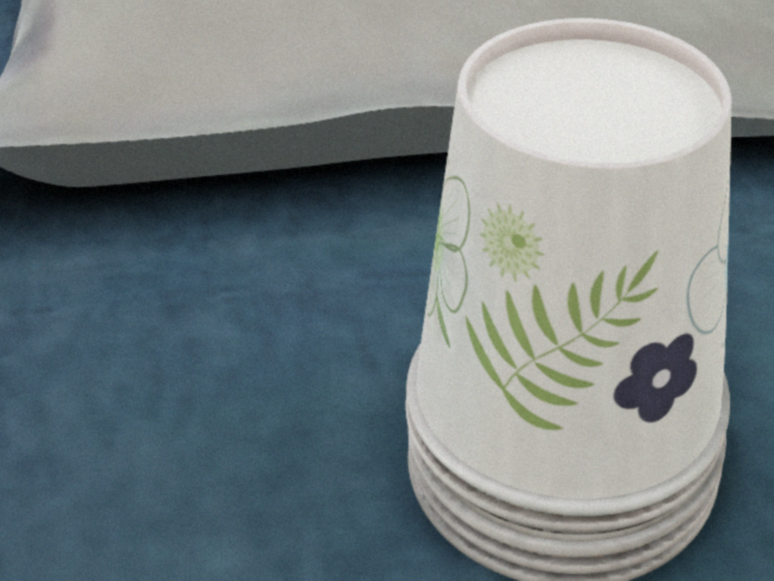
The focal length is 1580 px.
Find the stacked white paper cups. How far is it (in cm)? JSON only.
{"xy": [556, 167], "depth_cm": 28.4}
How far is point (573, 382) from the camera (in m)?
0.308
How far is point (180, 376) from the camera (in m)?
0.385
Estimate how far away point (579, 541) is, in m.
0.330
